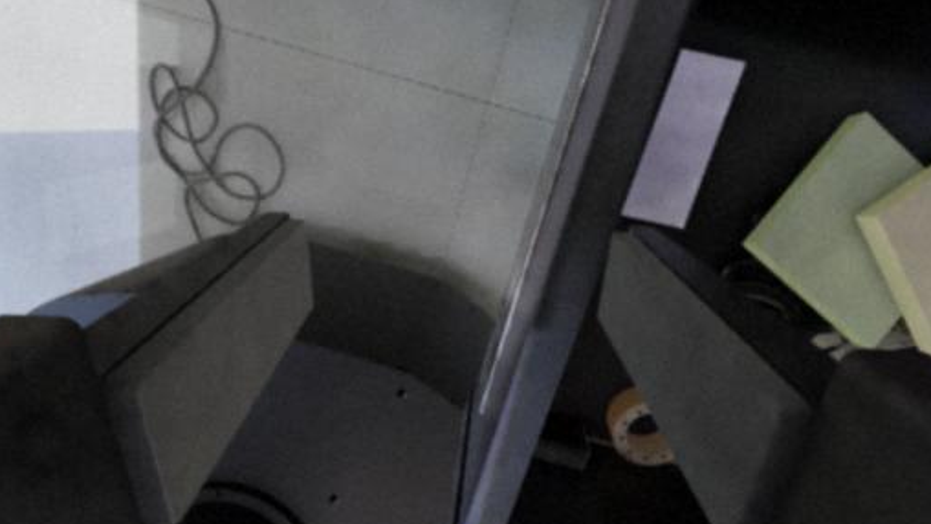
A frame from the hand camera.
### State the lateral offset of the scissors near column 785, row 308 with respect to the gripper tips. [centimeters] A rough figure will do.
16cm to the right.

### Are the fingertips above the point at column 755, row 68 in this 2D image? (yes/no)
No.

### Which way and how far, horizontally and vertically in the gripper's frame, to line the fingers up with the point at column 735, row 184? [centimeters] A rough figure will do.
14cm to the right, 2cm down.

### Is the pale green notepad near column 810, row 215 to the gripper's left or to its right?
Right.

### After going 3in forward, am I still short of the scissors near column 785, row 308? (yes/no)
Yes.

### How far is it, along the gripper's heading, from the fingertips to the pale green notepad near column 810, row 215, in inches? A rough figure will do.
Approx. 5in.

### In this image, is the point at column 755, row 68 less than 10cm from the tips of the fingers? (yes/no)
No.

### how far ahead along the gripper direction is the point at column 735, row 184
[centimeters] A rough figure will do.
Approx. 15cm.

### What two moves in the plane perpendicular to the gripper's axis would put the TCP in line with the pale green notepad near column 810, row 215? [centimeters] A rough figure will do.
16cm to the right, 3cm down.

